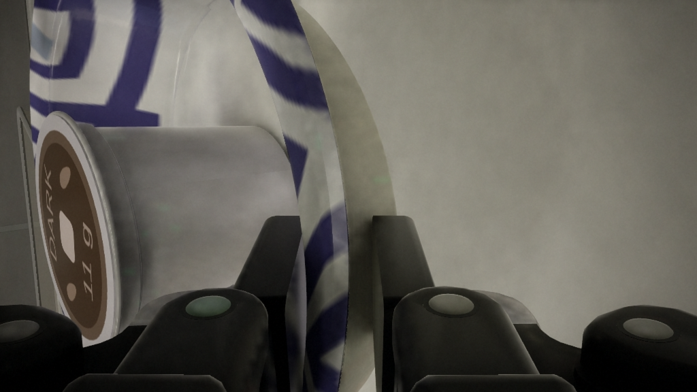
- Roughly how far is the spot at pixel (x=625, y=295) from the spot at pixel (x=13, y=216) in the actual scene?
- That's roughly 21.8 inches.
- Out of the spot at pixel (x=625, y=295) and the spot at pixel (x=13, y=216), which one is the farther away?
- The spot at pixel (x=13, y=216) is the farther one.
- Can you tell how far the spot at pixel (x=539, y=26) is from the camera?
- I'd estimate 8.8 inches.
- Give me the depth of the spot at pixel (x=65, y=115).
- Maybe 5.2 inches.
